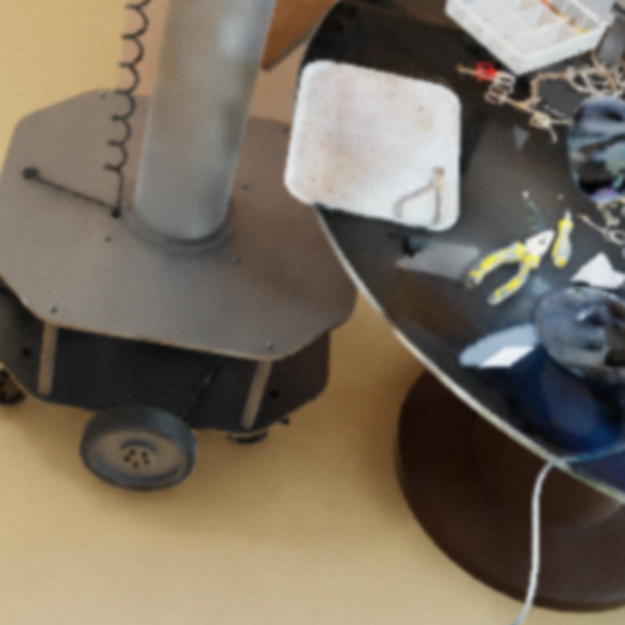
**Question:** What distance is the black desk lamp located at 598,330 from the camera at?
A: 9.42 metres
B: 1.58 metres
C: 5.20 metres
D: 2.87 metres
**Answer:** B

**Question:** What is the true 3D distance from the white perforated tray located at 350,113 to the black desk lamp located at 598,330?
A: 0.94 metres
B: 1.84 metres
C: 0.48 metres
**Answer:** C

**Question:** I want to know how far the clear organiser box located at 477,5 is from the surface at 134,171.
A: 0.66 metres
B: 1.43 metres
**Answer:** A

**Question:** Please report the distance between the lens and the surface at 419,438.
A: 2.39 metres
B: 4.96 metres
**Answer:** A

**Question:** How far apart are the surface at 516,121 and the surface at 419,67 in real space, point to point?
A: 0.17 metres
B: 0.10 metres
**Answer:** A

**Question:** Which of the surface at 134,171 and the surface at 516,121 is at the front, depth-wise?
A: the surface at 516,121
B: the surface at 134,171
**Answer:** A

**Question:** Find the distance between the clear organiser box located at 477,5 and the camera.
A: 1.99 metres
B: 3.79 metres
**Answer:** A

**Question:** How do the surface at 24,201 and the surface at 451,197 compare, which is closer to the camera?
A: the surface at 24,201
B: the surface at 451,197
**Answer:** B

